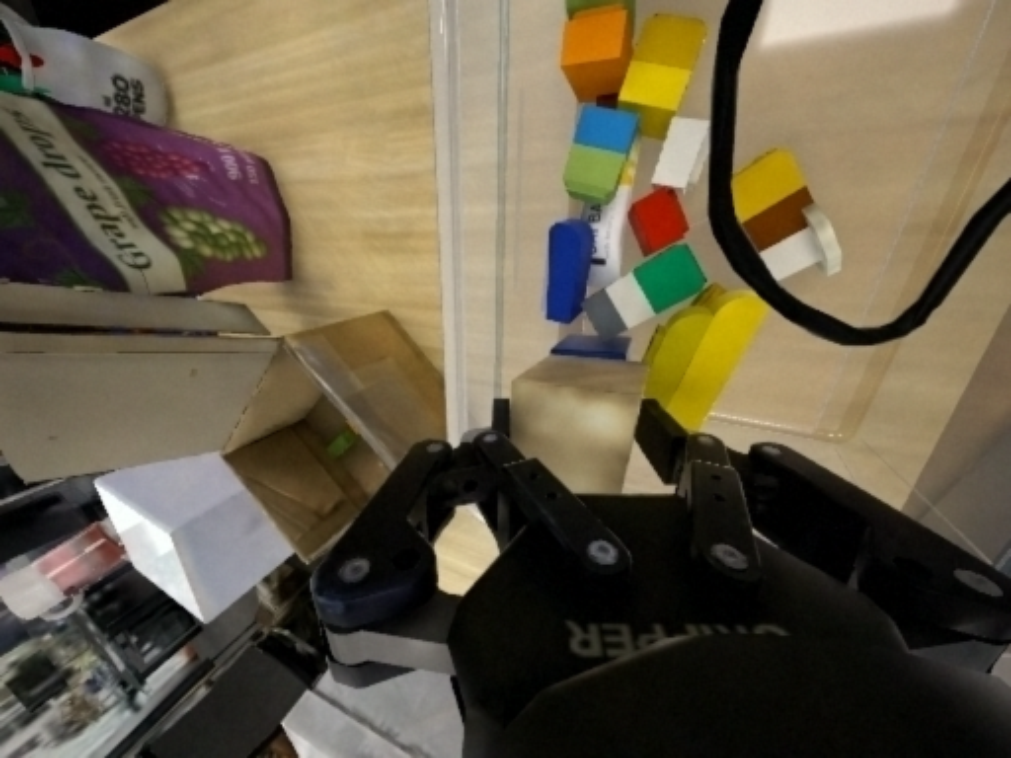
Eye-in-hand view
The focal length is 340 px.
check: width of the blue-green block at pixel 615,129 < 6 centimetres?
Yes.
